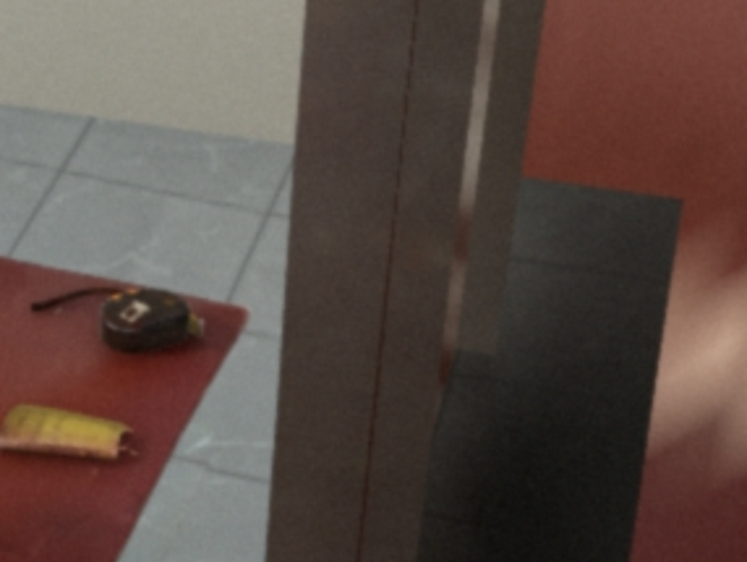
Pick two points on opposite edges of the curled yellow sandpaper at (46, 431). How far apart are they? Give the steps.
Real span: about 10.4 cm
Endpoints: (0, 426), (119, 439)
Span in pixels = sqrt((119 - 0)^2 + (439 - 426)^2) = 120 px
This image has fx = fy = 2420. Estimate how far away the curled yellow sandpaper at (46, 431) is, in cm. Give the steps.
Distance from the camera = focal length * real span / span in pixels = 2420 * 10.4 / 120 = 209.7 cm
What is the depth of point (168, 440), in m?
2.108
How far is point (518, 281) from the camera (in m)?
3.643
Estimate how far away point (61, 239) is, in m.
3.729
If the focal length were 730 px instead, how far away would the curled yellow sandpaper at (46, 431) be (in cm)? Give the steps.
Distance from the camera = focal length * real span / span in pixels = 730 * 10.4 / 120 = 63.3 cm
